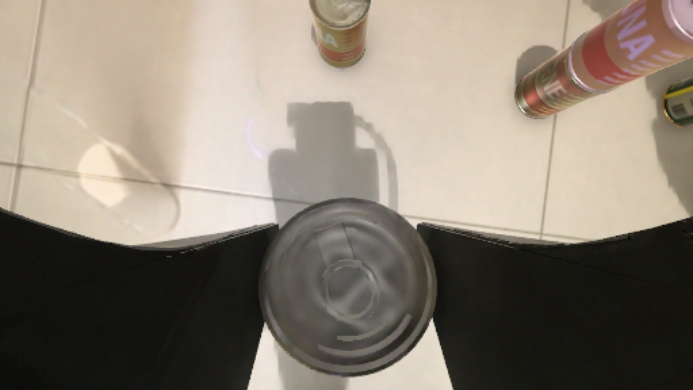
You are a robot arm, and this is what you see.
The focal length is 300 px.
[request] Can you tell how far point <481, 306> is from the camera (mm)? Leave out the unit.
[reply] 66
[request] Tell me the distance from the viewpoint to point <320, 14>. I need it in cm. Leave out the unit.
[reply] 26.0
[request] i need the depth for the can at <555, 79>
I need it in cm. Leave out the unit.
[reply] 27.1
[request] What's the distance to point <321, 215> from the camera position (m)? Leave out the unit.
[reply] 0.094
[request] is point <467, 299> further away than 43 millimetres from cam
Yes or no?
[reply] Yes
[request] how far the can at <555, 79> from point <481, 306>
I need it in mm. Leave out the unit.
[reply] 290
